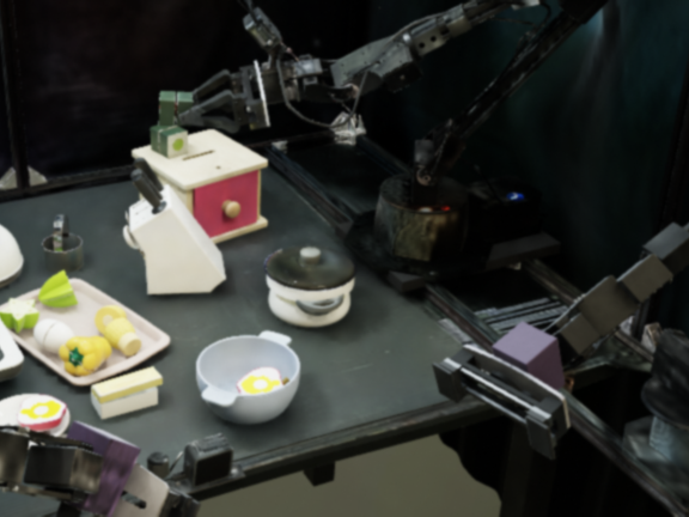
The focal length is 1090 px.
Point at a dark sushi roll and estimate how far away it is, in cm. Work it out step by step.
Pixel: (168, 114)
Edge pixels: (167, 90), (167, 125)
Size in pixels = 125 - 90 = 35 px
Real size ~ 4.8 cm
Depth = focal length * real size / size in pixels = 1090 * 4.8 / 35 = 149.5 cm
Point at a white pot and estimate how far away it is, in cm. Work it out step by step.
Pixel: (309, 312)
Edge pixels: (268, 300), (350, 303)
Size in pixels = sqrt((350 - 268)**2 + (303 - 300)**2) = 82 px
Real size ~ 10.8 cm
Depth = focal length * real size / size in pixels = 1090 * 10.8 / 82 = 143.6 cm
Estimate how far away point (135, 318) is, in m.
1.418
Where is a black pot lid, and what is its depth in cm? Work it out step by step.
Pixel: (305, 263)
Edge pixels: (264, 267), (356, 267)
Size in pixels = 356 - 264 = 92 px
Real size ~ 12.0 cm
Depth = focal length * real size / size in pixels = 1090 * 12.0 / 92 = 142.2 cm
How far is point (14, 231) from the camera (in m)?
1.647
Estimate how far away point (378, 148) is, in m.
1.904
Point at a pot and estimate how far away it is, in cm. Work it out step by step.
Pixel: (231, 359)
Edge pixels: (198, 388), (300, 371)
Size in pixels = sqrt((300 - 198)**2 + (388 - 371)**2) = 103 px
Real size ~ 11.7 cm
Depth = focal length * real size / size in pixels = 1090 * 11.7 / 103 = 123.8 cm
